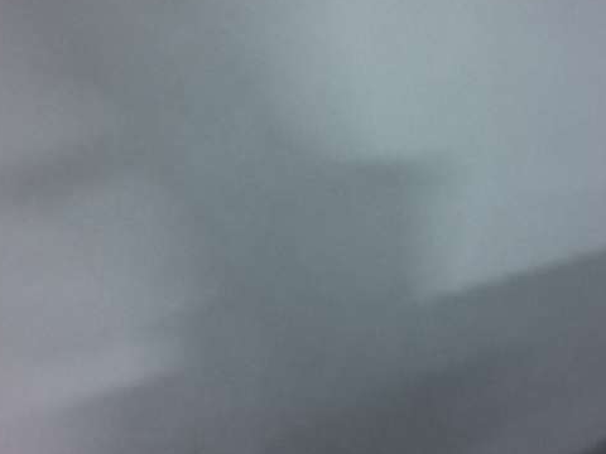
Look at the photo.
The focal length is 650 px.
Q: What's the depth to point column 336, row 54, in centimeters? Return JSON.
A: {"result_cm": 15.4}
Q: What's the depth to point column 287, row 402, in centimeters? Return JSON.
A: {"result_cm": 16.6}
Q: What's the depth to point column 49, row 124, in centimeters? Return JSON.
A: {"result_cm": 12.3}
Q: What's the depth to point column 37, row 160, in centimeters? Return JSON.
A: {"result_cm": 12.3}
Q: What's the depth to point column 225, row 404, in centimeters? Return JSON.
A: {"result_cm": 15.6}
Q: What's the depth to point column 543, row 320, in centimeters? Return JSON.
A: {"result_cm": 21.8}
